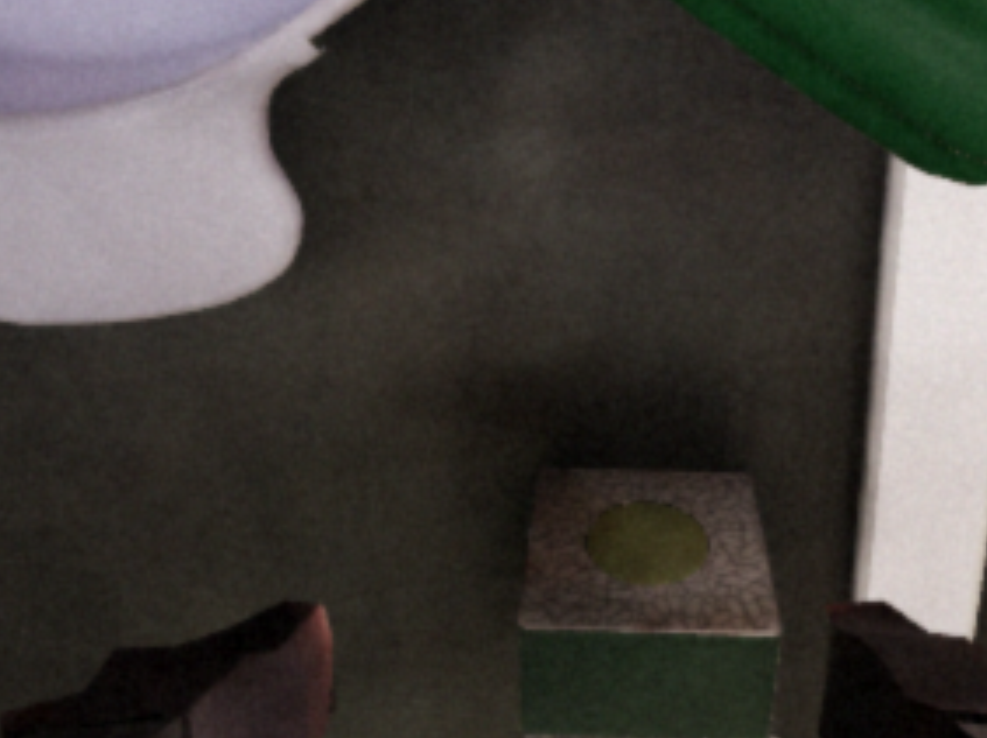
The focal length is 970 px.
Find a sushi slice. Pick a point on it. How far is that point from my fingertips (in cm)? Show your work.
Where the fingertips would meet: at (575, 666), depth ≈ 10.6 cm
Sushi slice: at (600, 645), depth ≈ 13.2 cm
Ahead = object depth - fingertip depth = 13.2 - 10.6 = 2.6 cm
Right of the fingertips ≈ 0.3 cm
Down from the fingertips ≈ 0.9 cm
Distance = √(ahead² + right² + down²) = √(2.6² + 0.3² + 0.9²) = 2.8 cm
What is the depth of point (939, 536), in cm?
16.2
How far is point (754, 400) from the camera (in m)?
0.159
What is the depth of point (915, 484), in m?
0.158
